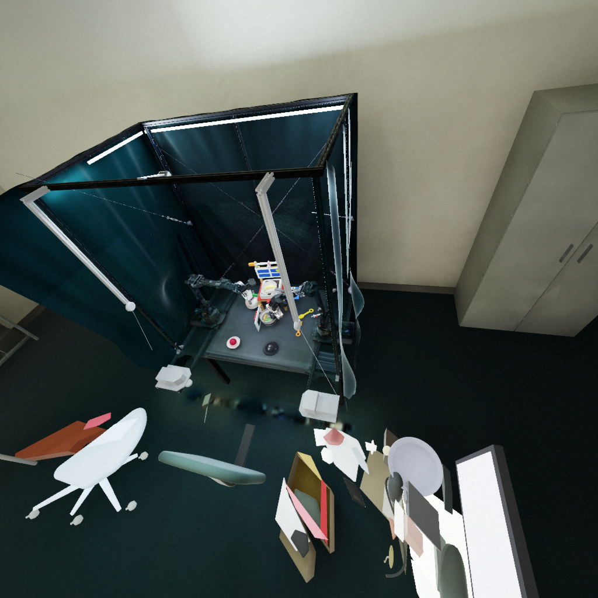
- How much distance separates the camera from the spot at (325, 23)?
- approx. 5.2 feet
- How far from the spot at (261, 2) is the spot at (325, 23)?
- approx. 1.3 feet
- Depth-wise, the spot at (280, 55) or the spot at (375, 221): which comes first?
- the spot at (280, 55)
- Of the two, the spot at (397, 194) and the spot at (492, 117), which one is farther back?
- the spot at (397, 194)
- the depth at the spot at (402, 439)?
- approx. 3.8 feet
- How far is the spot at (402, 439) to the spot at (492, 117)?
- approx. 6.7 feet
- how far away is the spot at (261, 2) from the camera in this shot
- approx. 5.1 feet
